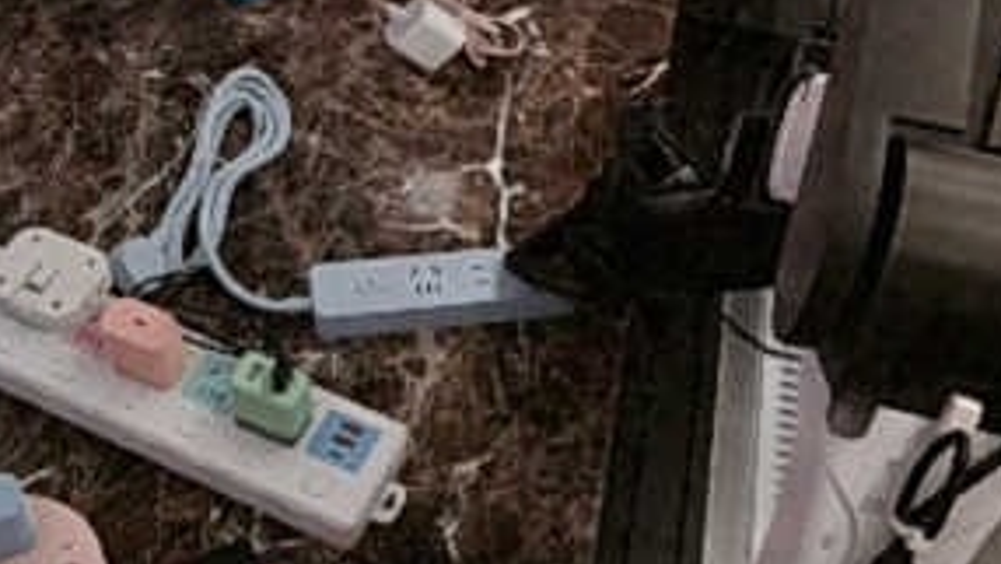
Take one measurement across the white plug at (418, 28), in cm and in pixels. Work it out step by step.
True span ≈ 6.2 cm
Endpoints: (385, 4), (451, 53)
Span in the image = √((451 − 385)² + (53 − 4)²) = 82 px
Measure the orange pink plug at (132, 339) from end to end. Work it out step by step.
True span ≈ 5.2 cm
Endpoints: (101, 327), (185, 360)
Span in the image = √((185 − 101)² + (360 − 327)²) = 90 px
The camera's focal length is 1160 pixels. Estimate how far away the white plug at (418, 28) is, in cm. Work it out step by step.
Distance from the camera = focal length × true span ÷ span in the image = 1160 × 6.2 ÷ 82 = 87.7 cm
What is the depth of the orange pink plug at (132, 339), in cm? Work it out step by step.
Distance from the camera = focal length × true span ÷ span in the image = 1160 × 5.2 ÷ 90 = 67.0 cm
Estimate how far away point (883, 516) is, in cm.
33.1
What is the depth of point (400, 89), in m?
0.884
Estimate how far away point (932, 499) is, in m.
0.320
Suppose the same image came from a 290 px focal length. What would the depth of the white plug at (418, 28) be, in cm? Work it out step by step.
Distance from the camera = focal length × true span ÷ span in the image = 290 × 6.2 ÷ 82 = 21.9 cm
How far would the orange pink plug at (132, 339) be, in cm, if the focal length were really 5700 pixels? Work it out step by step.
Distance from the camera = focal length × true span ÷ span in the image = 5700 × 5.2 ÷ 90 = 329.3 cm
